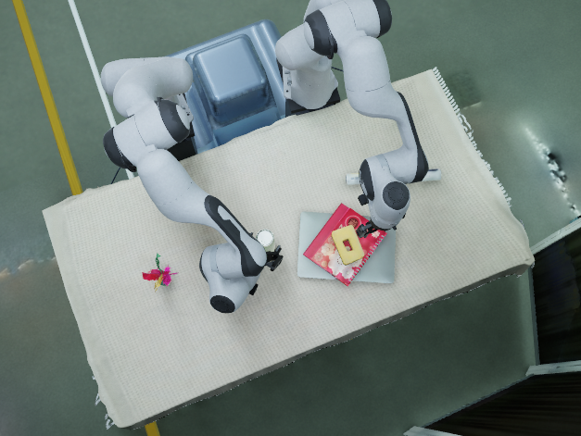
camera range to the colorful decorative toy at column 157, row 274 (m)	2.04
distance camera to the gray laptop at column 306, row 234 (m)	2.17
which farther the surface at column 326, row 6 or the surface at column 487, row 279	surface at column 487, row 279
3D distance between the gray laptop at column 306, row 234 and the colorful decorative toy at column 157, row 274 (m)	0.48
spatial distance the surface at column 230, row 157 to the yellow block at column 354, row 255 (m)	0.52
viewer distance to the surface at column 451, row 226 (m)	2.20
distance camera to the surface at column 237, row 80 (m)	2.29
the yellow block at column 354, row 255 depth from viewpoint (m)	2.12
